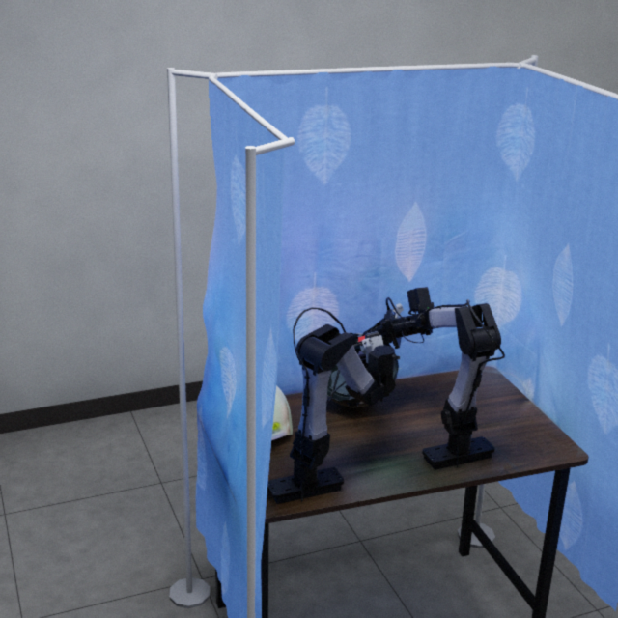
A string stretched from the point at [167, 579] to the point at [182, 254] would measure 1.42 m.
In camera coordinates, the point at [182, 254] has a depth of 4.03 m.
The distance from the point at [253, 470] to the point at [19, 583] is 1.56 m.
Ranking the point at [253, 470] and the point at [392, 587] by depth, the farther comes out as the point at [392, 587].
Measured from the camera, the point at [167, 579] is 3.23 m away.
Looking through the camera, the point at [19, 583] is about 3.19 m away.
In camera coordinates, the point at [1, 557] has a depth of 3.31 m.
